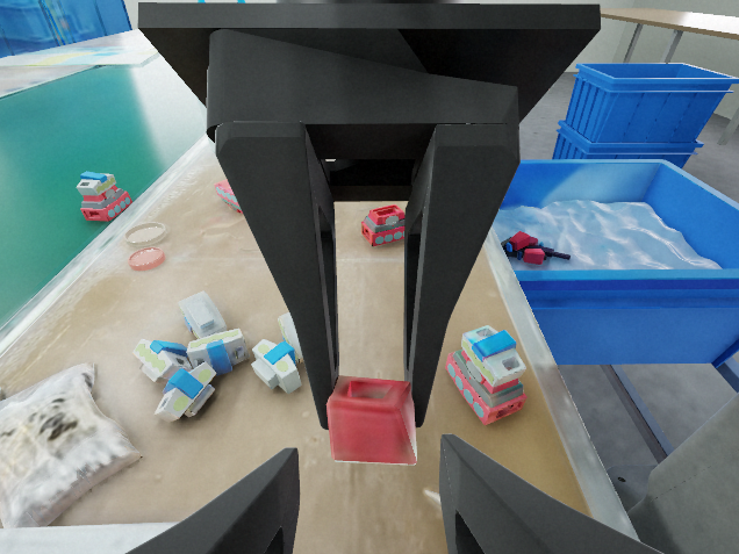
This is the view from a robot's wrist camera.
<question>Which is closest to the gripper fingers — the red block at pixel (375, 426) or the spot at pixel (88, 443)?</question>
<answer>red block at pixel (375, 426)</answer>
<question>How far ahead along the tool axis is the spot at pixel (57, 421) from the TCP in metres? Number only.</question>
<answer>0.122</answer>
<question>What's the approach-axis offset to the spot at pixel (732, 510) from the fingertips in metres? Number only.</question>
<answer>0.099</answer>
<question>In the end effector's frame, what's the up/down move from the current aim to the spot at pixel (732, 510) in metres? Number only. Use signs: + is down.</question>
<answer>0.107</answer>
<question>Which way is the spot at pixel (57, 421) from the fingertips, left or right, and how far in metres? Number only. Use signs: + is right.</question>
<answer>-0.182</answer>
<question>Is the spot at pixel (732, 510) on the gripper's right or left side?</question>
<answer>right</answer>
